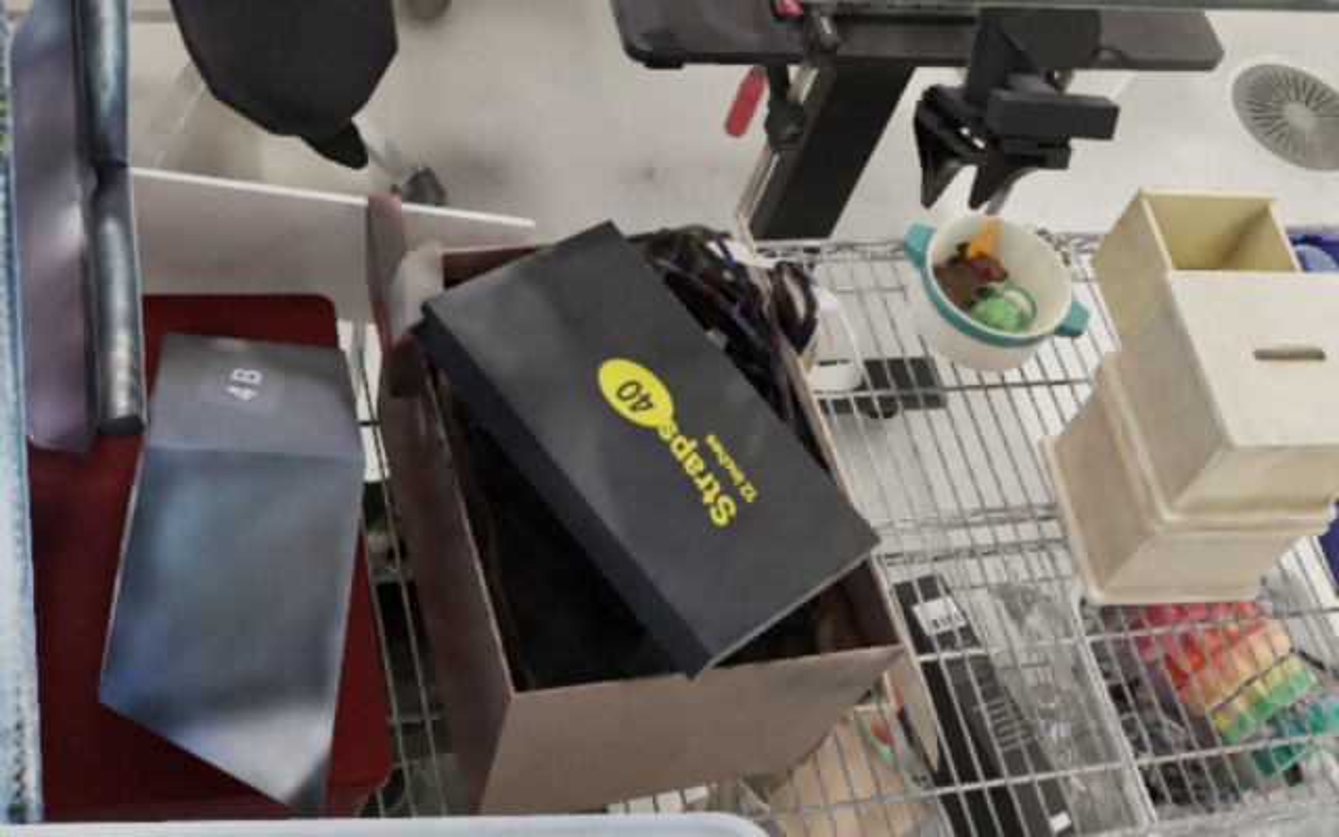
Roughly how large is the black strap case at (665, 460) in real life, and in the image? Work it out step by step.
True span ~ 26.5 cm
Edges: (508, 263), (788, 614)
Apparent span = sqrt((788 - 508)**2 + (614 - 263)**2) = 449 px
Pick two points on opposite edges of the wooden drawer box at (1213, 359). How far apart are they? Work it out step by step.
True span ~ 25.7 cm
Edges: (1213, 188), (1213, 525)
Apparent span = 525 - 188 = 337 px
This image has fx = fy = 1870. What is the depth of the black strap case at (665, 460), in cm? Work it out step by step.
Distance from the camera = focal length * true span / apparent span = 1870 * 26.5 / 449 = 110.4 cm
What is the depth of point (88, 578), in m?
1.06
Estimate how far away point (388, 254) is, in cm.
115.1
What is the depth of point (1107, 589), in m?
1.42
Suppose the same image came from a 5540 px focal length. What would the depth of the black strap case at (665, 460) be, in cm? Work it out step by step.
Distance from the camera = focal length * true span / apparent span = 5540 * 26.5 / 449 = 327.0 cm
